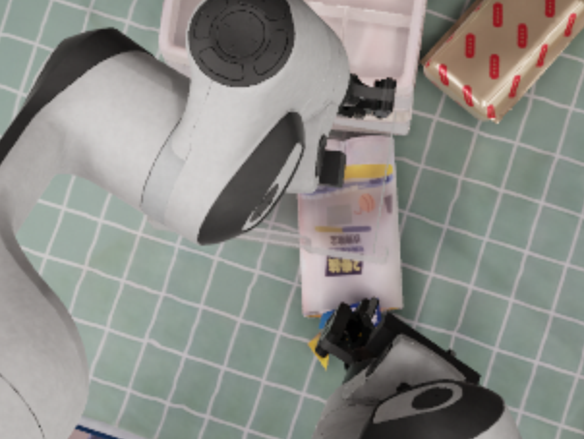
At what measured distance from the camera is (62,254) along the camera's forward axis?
1.804 m

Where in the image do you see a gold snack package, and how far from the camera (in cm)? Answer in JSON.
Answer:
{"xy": [496, 66], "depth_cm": 175.7}

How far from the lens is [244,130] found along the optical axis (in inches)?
48.21

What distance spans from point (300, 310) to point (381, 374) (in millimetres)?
324

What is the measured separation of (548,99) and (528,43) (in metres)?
0.068

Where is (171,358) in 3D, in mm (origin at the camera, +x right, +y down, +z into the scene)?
(-114, 132, 1786)

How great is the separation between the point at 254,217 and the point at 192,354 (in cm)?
53.0

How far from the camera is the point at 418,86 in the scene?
1.807 metres

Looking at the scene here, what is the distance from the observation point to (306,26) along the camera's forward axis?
4.008 ft

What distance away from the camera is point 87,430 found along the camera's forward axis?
5.854 ft

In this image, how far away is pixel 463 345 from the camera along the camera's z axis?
5.821ft

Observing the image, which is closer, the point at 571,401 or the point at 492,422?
the point at 492,422

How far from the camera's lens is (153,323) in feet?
5.877

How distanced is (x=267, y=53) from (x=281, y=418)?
0.643 meters

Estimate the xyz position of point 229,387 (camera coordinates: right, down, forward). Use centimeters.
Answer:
(-5.9, 15.8, 178.0)

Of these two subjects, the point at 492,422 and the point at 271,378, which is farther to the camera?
the point at 271,378

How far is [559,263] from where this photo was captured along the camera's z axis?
1778 millimetres
